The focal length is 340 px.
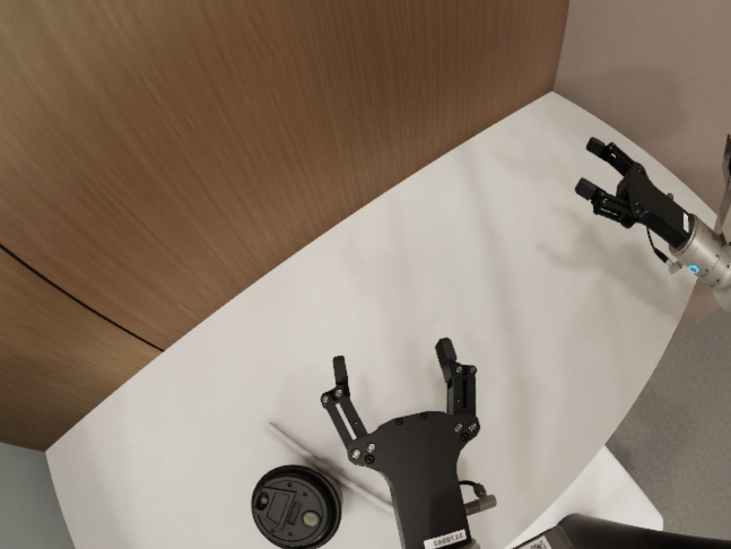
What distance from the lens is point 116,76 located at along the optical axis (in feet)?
0.639

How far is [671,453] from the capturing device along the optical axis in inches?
30.99

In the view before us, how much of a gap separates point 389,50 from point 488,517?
569mm

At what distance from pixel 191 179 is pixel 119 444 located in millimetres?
424

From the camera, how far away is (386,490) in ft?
1.093

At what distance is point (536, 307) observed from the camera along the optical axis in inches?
16.55

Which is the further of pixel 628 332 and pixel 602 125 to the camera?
pixel 602 125

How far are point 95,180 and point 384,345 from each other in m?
0.381

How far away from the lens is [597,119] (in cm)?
61.0

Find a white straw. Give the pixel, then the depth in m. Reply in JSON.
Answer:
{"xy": [355, 488], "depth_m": 0.330}

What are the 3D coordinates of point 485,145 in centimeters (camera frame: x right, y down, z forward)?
(23.0, -24.6, 58.7)

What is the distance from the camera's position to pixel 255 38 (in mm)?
255

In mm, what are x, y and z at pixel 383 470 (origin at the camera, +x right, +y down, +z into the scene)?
(13, 122, 186)

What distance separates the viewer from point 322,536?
241mm

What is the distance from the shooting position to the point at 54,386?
13.05 inches

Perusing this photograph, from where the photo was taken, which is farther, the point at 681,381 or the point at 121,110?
the point at 681,381

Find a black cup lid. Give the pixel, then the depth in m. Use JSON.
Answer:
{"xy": [298, 488], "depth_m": 0.255}

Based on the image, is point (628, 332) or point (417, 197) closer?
point (628, 332)

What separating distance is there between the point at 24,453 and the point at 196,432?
40.0 cm
